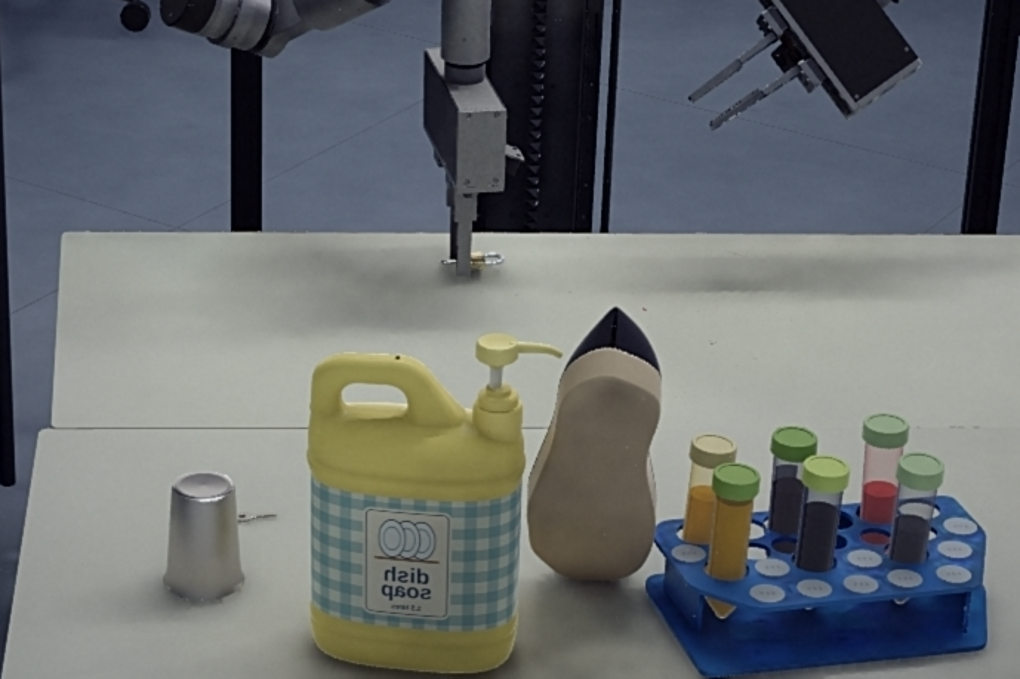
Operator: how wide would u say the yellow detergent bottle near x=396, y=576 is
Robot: The real-world width of the yellow detergent bottle near x=396, y=576 is close to 0.14m.
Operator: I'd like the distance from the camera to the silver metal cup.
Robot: Looking through the camera, the silver metal cup is about 2.09m away.
